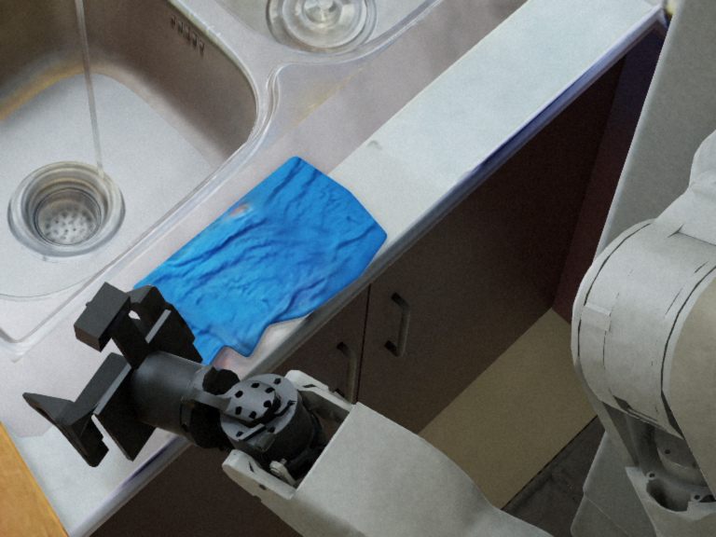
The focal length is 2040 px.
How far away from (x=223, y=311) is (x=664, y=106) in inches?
21.92

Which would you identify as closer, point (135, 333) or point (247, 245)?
point (135, 333)

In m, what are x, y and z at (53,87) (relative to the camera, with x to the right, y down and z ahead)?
(-0.309, -0.184, 2.065)

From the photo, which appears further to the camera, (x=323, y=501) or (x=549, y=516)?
(x=549, y=516)

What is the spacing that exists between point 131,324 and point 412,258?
479mm

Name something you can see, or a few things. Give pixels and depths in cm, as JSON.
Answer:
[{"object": "sink drain strainer", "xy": [58, 210], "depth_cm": 205.3}, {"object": "blue cloth", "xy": [246, 282], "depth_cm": 177.0}]

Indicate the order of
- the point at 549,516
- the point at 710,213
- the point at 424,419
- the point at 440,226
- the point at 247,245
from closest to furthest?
the point at 710,213, the point at 247,245, the point at 440,226, the point at 549,516, the point at 424,419

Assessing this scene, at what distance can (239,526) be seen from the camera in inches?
83.29

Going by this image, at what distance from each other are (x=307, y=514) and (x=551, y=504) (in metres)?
0.84

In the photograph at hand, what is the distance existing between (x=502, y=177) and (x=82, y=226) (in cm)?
42.6

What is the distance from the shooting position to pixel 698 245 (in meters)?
1.19

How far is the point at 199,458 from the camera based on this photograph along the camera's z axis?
6.085 feet

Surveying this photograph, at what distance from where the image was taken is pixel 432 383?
2.33 m

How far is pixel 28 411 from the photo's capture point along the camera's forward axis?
1.71 metres

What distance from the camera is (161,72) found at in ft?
6.70

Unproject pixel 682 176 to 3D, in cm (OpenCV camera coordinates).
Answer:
(21.7, -6.1, 135.8)

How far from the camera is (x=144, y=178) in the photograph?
202.5cm

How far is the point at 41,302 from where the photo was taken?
69.89 inches
